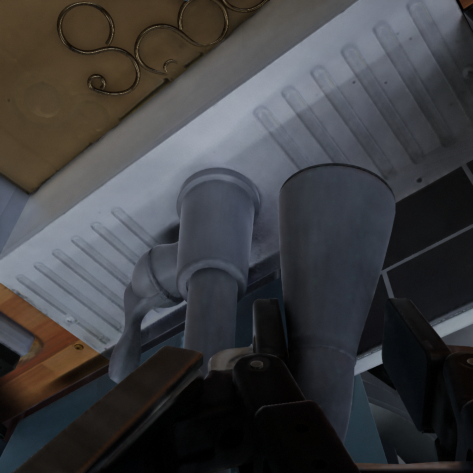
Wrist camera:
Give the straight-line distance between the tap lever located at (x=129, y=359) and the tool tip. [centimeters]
14.1 cm
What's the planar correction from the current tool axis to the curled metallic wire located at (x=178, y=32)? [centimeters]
6.6 cm left, 9.9 cm up
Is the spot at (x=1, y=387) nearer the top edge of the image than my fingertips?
No
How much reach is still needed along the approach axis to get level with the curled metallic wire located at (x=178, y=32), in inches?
9.5 in
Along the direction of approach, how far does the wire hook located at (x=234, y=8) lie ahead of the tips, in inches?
9.6 in
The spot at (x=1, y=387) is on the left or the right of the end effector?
Left
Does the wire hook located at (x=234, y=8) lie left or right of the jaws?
Left
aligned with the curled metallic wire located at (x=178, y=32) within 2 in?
No
